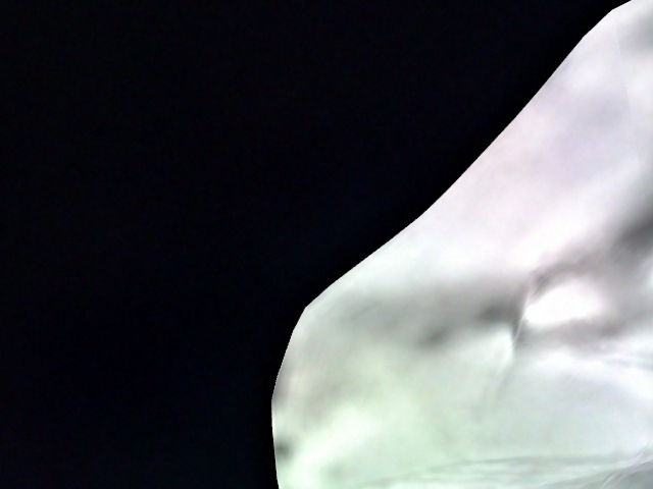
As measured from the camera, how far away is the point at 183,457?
138mm

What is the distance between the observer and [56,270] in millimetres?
119

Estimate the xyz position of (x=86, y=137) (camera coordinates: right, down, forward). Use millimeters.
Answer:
(-34, -15, 109)

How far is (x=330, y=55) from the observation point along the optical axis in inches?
4.10

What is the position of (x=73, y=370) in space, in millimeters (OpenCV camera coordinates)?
(-43, 21, 128)

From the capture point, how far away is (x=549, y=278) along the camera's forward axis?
114mm

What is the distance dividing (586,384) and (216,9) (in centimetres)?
8.0

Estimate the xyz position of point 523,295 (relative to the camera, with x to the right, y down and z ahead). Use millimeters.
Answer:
(30, 8, 114)

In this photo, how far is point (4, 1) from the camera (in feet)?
0.329

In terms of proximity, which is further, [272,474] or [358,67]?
[272,474]

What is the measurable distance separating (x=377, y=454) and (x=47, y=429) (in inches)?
2.29

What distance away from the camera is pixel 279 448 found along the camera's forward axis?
0.127m

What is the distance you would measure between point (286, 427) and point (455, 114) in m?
0.058

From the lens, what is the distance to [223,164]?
0.366ft

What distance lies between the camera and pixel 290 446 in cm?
12.7

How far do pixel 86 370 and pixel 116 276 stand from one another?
0.020m

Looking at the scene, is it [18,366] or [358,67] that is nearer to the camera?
[358,67]

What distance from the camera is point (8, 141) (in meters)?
0.109

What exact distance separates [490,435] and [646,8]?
0.069m

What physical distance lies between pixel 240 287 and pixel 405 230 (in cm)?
2.9
